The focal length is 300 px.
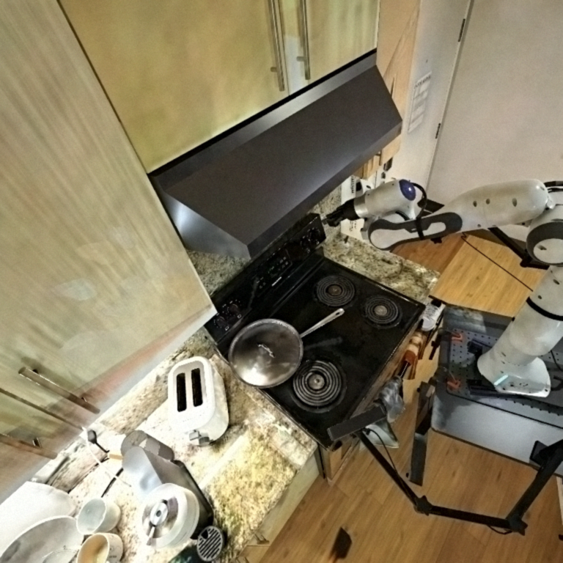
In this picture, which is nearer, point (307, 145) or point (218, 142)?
point (218, 142)

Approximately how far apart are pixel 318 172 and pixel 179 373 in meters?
0.897

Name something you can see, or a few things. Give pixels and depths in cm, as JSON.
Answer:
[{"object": "white toaster", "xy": [209, 412], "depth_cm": 104.5}, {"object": "coffee maker", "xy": [166, 513], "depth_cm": 76.8}, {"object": "pan lid", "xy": [264, 363], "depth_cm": 121.7}]

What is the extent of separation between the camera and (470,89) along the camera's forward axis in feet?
7.187

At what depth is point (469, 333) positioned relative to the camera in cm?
128.2

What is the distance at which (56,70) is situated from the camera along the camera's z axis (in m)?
0.384

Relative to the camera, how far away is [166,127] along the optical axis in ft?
1.692

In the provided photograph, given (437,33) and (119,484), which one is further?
(437,33)

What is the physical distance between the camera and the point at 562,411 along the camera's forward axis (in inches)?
41.00

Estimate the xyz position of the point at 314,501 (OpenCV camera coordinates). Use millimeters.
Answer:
(185, 1242, 1702)

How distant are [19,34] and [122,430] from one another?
1257mm

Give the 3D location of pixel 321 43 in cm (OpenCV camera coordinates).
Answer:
(9.2, -54.6, 69.1)

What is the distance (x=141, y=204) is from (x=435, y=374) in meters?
1.170

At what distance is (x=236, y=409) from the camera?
1231mm

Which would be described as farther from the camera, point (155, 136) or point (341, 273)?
point (341, 273)

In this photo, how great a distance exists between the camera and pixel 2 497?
0.586 meters

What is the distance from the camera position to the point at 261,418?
1.194 meters

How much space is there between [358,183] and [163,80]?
69.1cm
